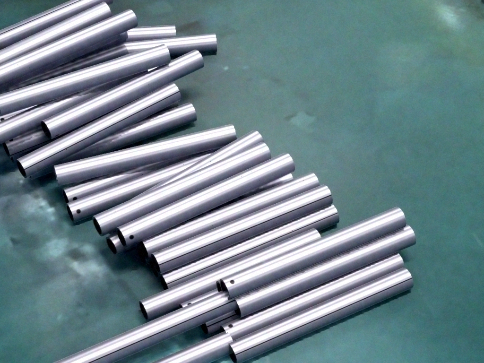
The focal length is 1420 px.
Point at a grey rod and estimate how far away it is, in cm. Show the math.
Pixel: (34, 94)
Opposite edges: (80, 69), (86, 89)
Size in the image = sqrt((86 - 80)^2 + (89 - 69)^2) = 21 px
Physical size: about 1.6 cm
Depth = focal length * physical size / size in the image = 1420 * 1.6 / 21 = 108.2 cm
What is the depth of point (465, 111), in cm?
113.4
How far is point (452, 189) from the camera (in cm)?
107.3
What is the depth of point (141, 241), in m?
1.009
